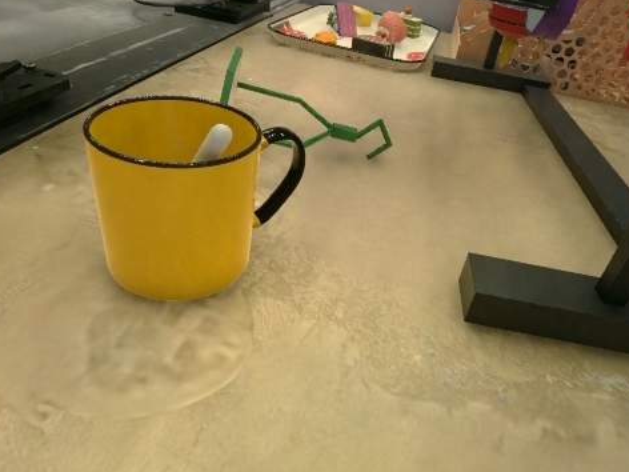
[INFO] less depth (the white tray at (305, 20) vs the swing at (233, 70)): the swing
[INFO] distance the swing at (233, 70) to the yellow mug at (147, 142): 4 in
[INFO] the yellow mug at (147, 142) distance from lens: 12 in
